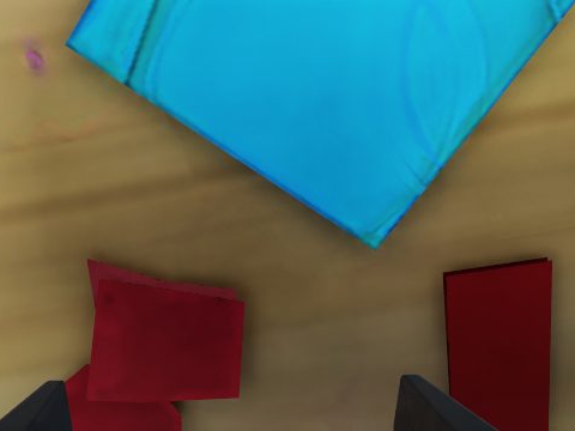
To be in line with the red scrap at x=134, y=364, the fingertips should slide 2.5cm left.
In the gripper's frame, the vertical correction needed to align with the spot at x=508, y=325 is 2.0cm down.
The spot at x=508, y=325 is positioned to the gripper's right.
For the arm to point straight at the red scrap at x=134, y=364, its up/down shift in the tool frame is 3.0cm down.
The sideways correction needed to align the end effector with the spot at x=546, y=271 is 8.4cm right.
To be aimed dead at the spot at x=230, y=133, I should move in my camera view up.
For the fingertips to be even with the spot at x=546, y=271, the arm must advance 5.2cm.
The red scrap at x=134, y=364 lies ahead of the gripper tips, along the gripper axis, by 4.7cm.
